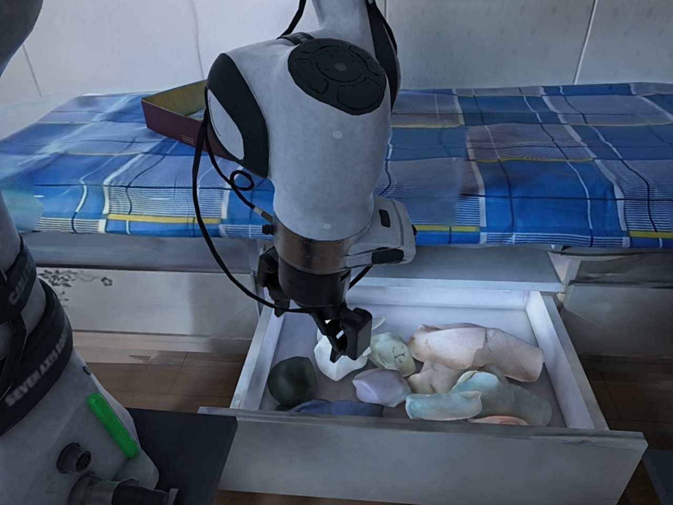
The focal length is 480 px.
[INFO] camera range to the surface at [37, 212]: 27.4 in
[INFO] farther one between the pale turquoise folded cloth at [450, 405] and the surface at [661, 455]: the pale turquoise folded cloth at [450, 405]
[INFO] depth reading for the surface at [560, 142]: 30.3 in
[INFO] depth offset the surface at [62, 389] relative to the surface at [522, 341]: -16.4 in
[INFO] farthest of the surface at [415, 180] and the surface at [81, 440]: the surface at [415, 180]
